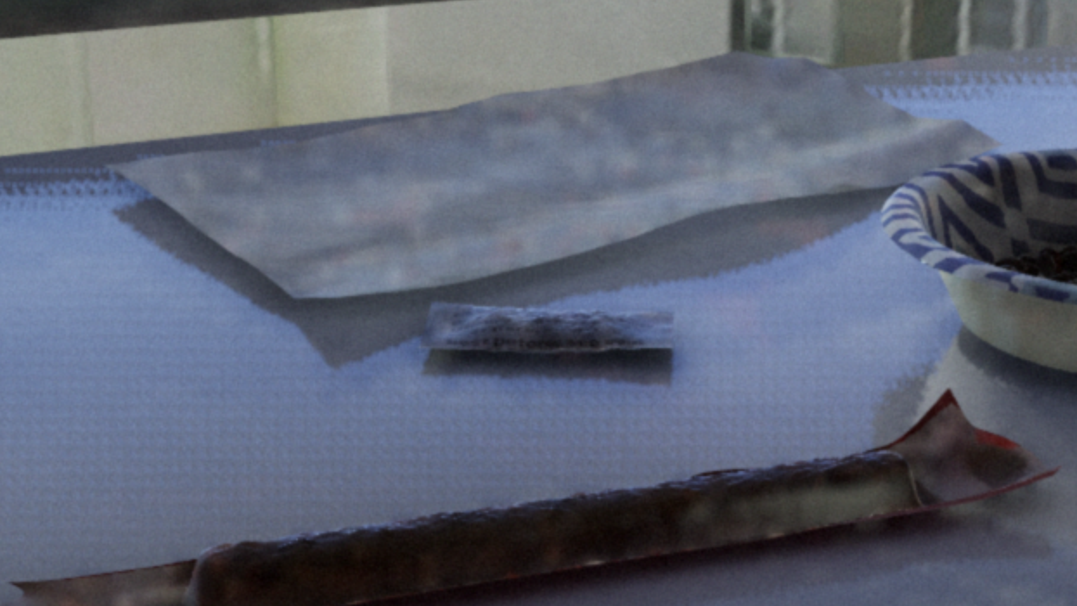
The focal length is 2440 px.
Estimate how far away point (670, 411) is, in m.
0.695
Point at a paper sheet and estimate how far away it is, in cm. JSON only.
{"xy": [409, 174], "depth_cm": 88.7}
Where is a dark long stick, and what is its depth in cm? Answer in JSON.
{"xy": [657, 515], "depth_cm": 60.1}
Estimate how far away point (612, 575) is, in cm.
59.9
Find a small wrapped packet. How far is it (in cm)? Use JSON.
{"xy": [537, 331], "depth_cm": 73.0}
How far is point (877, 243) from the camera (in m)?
0.833
